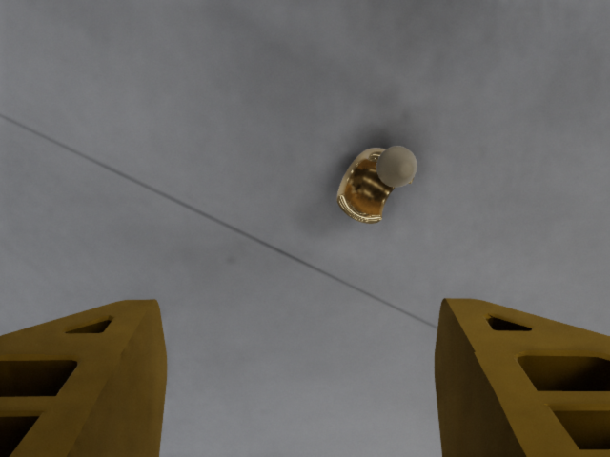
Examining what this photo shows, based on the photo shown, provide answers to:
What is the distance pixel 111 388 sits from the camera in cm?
7.4

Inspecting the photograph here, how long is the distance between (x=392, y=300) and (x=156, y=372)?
0.202 feet

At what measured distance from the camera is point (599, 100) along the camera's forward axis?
118 millimetres

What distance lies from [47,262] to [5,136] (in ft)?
0.095

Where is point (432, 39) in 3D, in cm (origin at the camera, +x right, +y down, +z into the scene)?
(2.0, -3.0, 11.2)

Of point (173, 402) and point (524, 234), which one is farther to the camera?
point (173, 402)

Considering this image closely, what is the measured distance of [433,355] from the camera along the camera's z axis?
15.6 cm

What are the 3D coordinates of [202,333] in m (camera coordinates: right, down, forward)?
(-0.022, 0.023, 0.155)

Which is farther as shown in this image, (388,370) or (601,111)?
(388,370)

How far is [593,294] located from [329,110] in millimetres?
66

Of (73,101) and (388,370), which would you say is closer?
(73,101)

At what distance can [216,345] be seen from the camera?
0.157 metres

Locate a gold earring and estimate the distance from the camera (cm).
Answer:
[365, 176], 12.6 cm

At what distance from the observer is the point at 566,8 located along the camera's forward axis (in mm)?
109

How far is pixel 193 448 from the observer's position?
180mm

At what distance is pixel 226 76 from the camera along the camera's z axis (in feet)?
0.387

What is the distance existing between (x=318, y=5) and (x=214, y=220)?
0.046 metres

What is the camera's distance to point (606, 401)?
6.7cm
